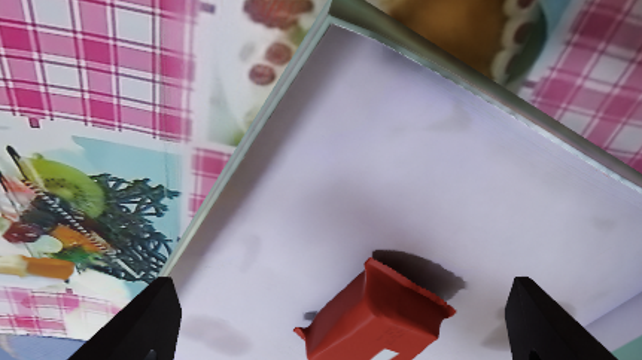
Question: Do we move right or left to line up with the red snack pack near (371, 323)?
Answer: right

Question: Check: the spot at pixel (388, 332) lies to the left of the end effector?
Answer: no

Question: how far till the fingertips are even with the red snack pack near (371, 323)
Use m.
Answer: 0.06 m

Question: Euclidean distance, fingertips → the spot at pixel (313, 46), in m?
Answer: 0.07 m

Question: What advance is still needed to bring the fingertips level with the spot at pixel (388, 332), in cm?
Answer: 6 cm

